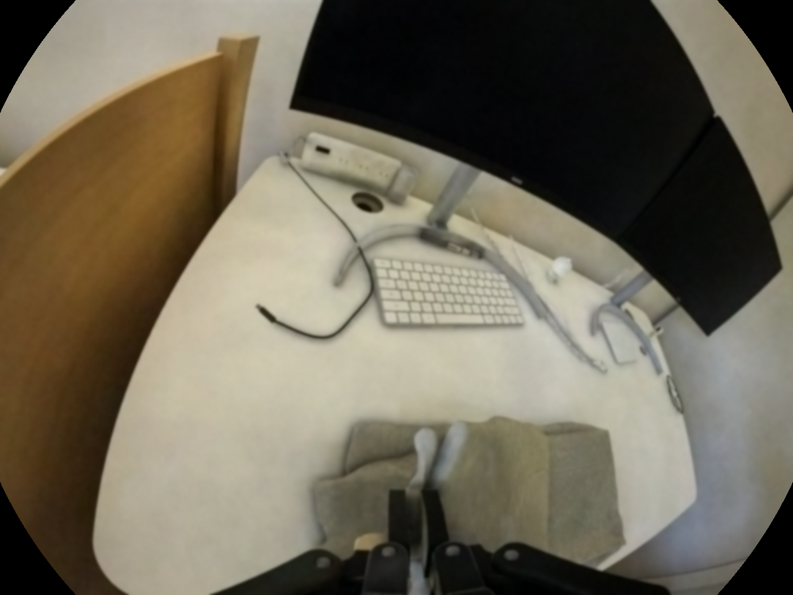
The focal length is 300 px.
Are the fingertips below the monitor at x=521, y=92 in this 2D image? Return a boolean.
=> true
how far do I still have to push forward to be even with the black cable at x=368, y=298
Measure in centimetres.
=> 28.5
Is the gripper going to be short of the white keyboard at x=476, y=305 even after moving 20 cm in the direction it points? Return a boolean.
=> true
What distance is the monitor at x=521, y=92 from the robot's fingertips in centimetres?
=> 39.7
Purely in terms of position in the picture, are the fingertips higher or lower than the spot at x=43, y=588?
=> higher
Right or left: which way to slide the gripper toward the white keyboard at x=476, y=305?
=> right
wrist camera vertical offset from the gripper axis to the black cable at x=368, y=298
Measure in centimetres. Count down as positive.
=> -11.2
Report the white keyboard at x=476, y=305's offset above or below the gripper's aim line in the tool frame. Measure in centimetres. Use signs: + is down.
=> -10.5
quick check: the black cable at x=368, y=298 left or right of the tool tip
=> left
